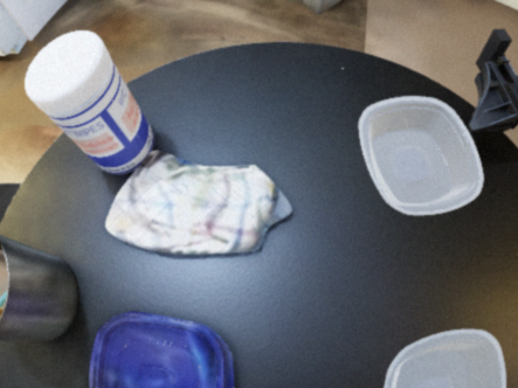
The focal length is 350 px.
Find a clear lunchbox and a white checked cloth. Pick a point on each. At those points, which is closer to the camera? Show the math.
Clear lunchbox: pixel (426, 144), depth ≈ 50.5 cm
White checked cloth: pixel (172, 221), depth ≈ 44.2 cm
Comparison: 44.2 < 50.5
Closer to the camera: white checked cloth
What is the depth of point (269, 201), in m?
0.467
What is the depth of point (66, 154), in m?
0.519
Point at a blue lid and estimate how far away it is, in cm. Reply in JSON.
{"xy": [166, 368], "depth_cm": 39.9}
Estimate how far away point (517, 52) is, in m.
1.543
